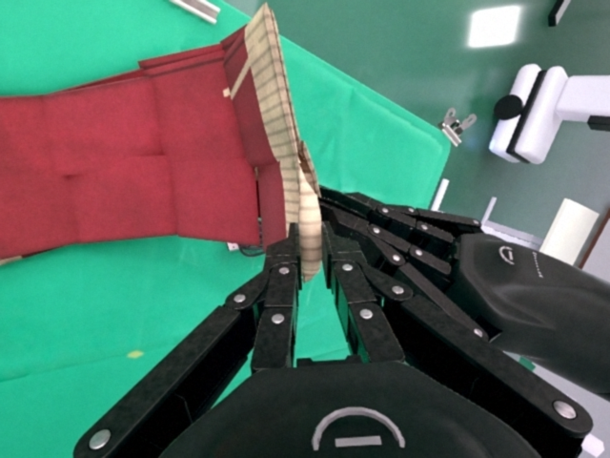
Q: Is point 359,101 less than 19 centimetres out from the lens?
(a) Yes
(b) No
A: b
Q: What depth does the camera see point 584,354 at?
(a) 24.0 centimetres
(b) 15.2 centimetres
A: b
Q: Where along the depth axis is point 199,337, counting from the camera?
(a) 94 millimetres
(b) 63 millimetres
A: a
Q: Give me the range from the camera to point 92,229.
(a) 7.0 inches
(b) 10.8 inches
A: b
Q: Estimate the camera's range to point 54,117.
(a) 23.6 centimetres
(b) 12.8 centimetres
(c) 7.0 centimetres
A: a
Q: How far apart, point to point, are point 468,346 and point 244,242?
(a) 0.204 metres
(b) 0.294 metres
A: a
